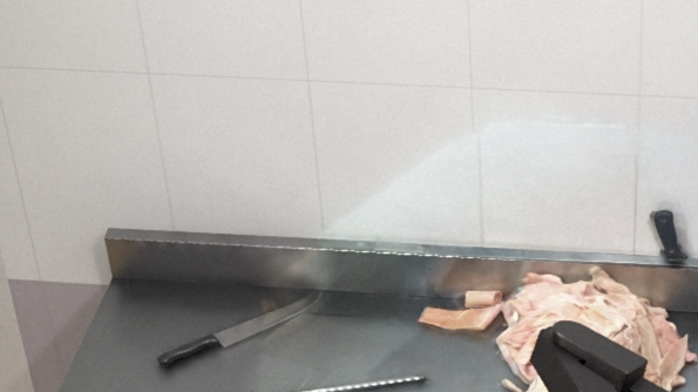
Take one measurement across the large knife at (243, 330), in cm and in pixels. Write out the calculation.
True span ≈ 33.5 cm
Edge pixels: (157, 362), (309, 306)
Span in pixels = √((309 − 157)² + (362 − 306)²) = 162 px
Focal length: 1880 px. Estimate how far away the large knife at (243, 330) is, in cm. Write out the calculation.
Distance from the camera = focal length × true span ÷ span in pixels = 1880 × 33.5 ÷ 162 = 388.8 cm
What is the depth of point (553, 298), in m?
3.632
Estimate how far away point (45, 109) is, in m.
3.692
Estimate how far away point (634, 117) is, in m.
3.501
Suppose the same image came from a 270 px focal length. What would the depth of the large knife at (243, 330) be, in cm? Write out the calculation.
Distance from the camera = focal length × true span ÷ span in pixels = 270 × 33.5 ÷ 162 = 55.8 cm
